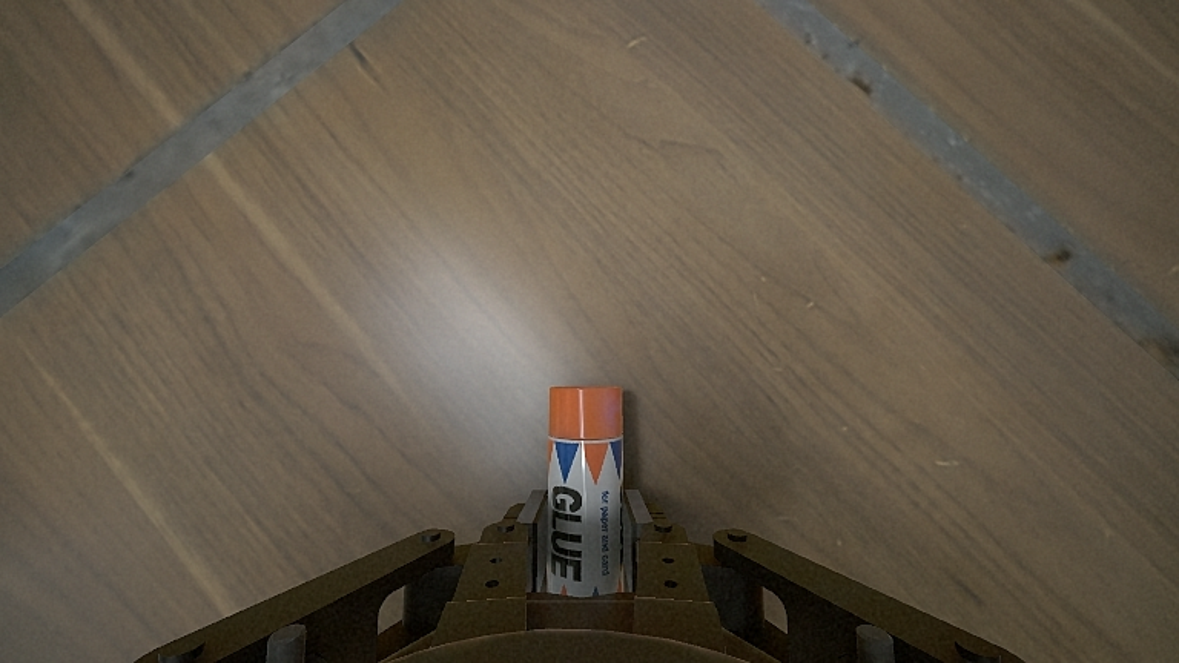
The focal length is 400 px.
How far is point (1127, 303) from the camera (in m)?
0.169
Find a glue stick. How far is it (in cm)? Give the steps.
Location: (588, 453)
Edge pixels: (548, 491), (622, 491)
Apparent span = 622 - 548 = 74 px
Physical span ~ 2.6 cm
Distance from the camera = focal length * physical span / apparent span = 400 * 2.6 / 74 = 14.1 cm
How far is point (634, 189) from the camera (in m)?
0.176
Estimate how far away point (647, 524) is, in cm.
11.2
